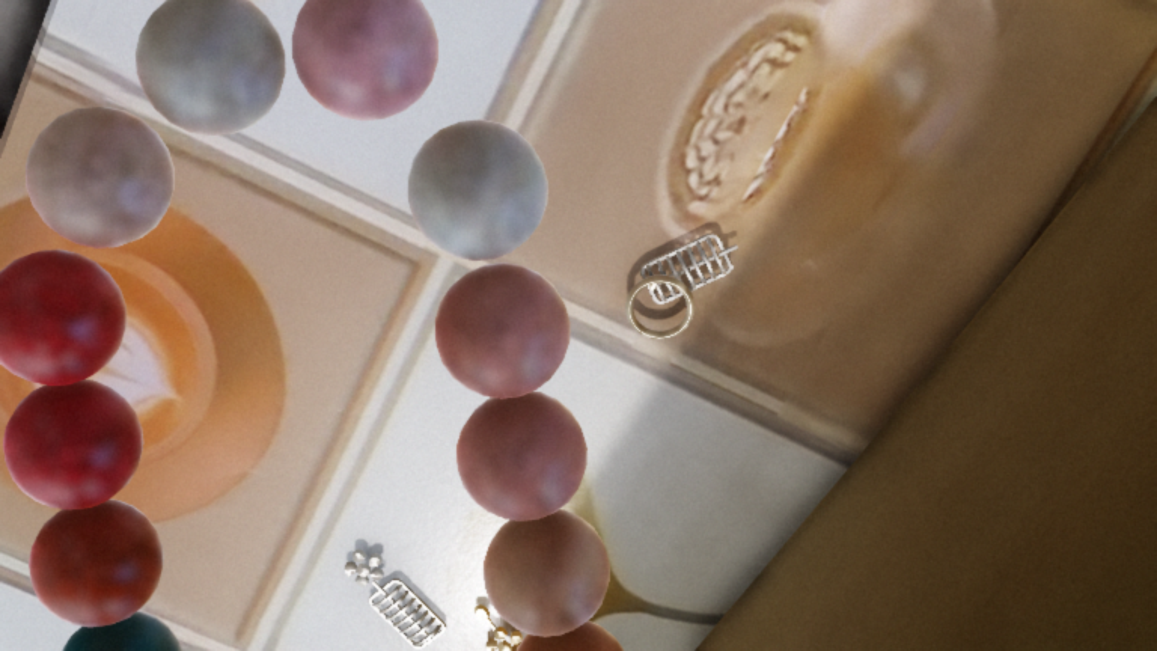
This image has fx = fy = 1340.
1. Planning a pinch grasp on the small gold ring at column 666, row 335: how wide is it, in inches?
0.5 inches
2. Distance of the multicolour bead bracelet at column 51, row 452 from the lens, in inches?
Roughly 3.6 inches.
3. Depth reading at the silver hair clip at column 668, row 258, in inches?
About 9.9 inches.
